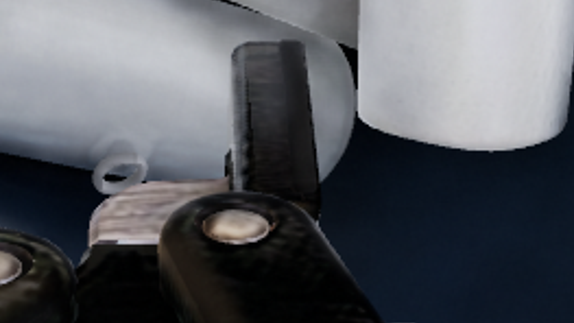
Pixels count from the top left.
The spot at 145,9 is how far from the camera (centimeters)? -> roughly 26.1 cm
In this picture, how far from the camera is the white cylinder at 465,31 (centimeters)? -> roughly 23.9 cm
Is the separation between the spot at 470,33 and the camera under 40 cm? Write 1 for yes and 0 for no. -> 1
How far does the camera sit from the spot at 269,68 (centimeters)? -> roughly 15.7 cm
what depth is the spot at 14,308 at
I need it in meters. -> roughly 0.113 m
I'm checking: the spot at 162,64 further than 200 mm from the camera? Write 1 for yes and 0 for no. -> 1
